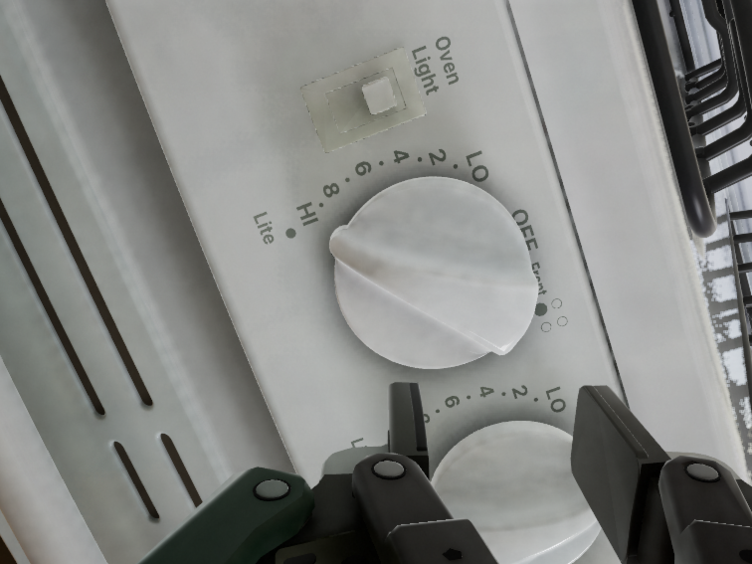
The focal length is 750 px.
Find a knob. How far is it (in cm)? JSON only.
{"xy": [429, 299], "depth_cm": 17.7}
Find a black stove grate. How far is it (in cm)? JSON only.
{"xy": [742, 43], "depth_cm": 25.2}
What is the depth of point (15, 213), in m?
0.235
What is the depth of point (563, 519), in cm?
19.5
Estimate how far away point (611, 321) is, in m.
0.207
